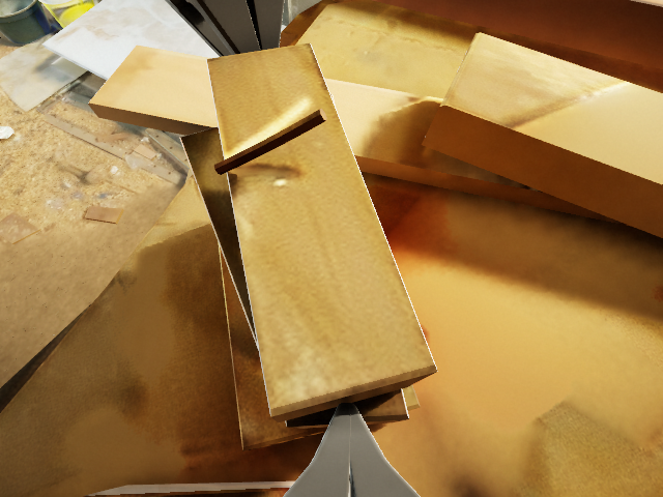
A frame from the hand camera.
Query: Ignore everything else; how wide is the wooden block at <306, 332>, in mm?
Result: Somewhere near 43 millimeters.
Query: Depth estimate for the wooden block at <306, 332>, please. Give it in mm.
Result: It's roughly 96 millimeters from the lens.
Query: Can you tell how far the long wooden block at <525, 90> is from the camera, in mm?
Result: It's about 223 millimeters away.
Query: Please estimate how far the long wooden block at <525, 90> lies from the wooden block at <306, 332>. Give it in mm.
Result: It's about 215 millimeters.
